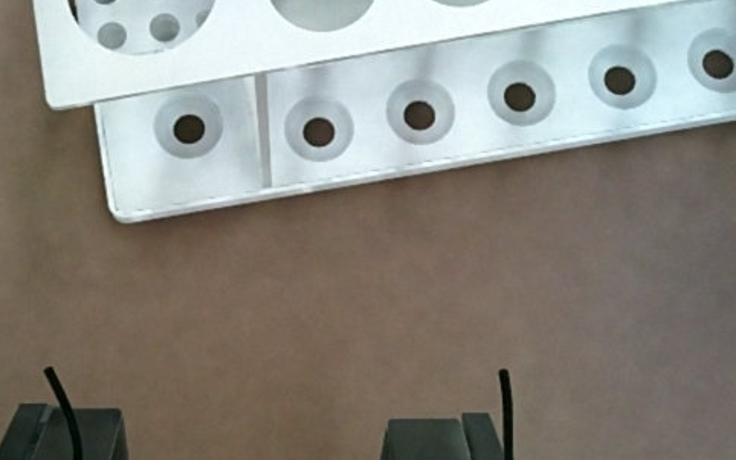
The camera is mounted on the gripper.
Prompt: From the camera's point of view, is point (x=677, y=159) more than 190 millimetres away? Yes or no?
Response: yes

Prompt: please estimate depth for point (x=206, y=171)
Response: Around 355 millimetres.

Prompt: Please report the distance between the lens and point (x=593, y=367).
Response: It's 353 millimetres away.

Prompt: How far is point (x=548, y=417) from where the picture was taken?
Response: Roughly 349 millimetres.

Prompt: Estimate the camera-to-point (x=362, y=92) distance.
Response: Roughly 363 millimetres from the viewpoint.

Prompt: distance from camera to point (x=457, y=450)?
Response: It's about 189 millimetres away.

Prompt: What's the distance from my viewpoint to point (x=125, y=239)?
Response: Point (x=125, y=239) sits about 355 millimetres away.

